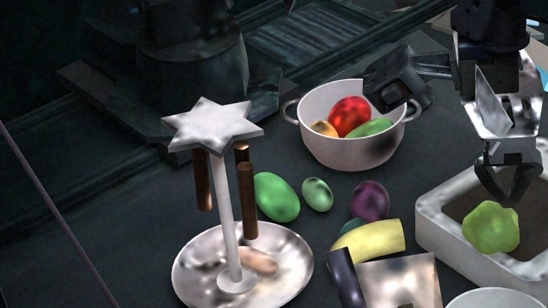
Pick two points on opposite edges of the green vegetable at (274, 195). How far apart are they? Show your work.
Actual size ≈ 4.0 cm
Edge pixels: (261, 210), (287, 183)
Size in the image = √((287 − 261)² + (210 − 183)²) = 37 px
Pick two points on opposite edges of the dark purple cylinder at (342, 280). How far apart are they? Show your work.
Actual size ≈ 1.9 cm
Edge pixels: (334, 284), (357, 276)
Size in the image = √((357 − 334)² + (284 − 276)²) = 24 px
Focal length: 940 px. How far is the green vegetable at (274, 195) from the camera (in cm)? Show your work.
Distance = focal length × actual size / size in the image = 940 × 4.0 / 37 = 101.6 cm
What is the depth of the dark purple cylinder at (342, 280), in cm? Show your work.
Distance = focal length × actual size / size in the image = 940 × 1.9 / 24 = 74.4 cm
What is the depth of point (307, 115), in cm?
109.0
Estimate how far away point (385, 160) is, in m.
1.050
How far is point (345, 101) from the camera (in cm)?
107.5
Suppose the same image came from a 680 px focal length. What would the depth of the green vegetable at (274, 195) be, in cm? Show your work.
Distance = focal length × actual size / size in the image = 680 × 4.0 / 37 = 73.5 cm
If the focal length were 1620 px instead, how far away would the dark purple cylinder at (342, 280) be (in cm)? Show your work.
Distance = focal length × actual size / size in the image = 1620 × 1.9 / 24 = 128.2 cm
